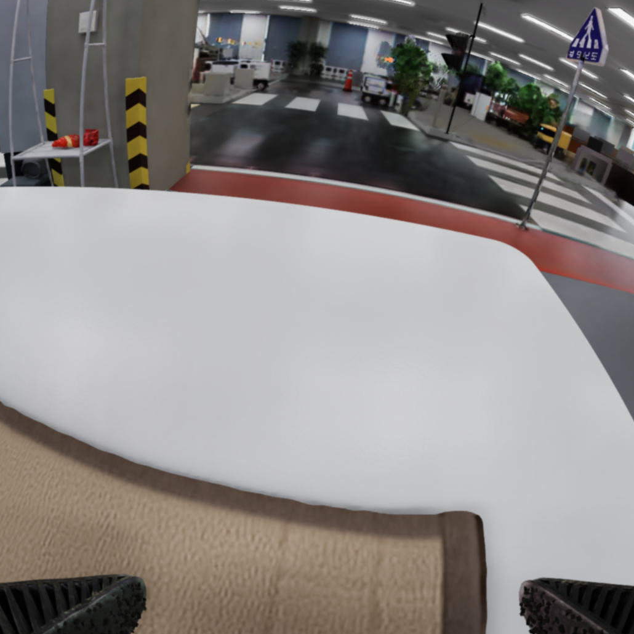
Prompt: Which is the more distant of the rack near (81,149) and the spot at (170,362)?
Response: the rack near (81,149)

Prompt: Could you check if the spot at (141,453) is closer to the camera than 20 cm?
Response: yep

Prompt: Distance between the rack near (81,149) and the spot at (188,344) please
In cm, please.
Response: around 177.1 cm

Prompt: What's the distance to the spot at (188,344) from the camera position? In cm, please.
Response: around 19.7 cm

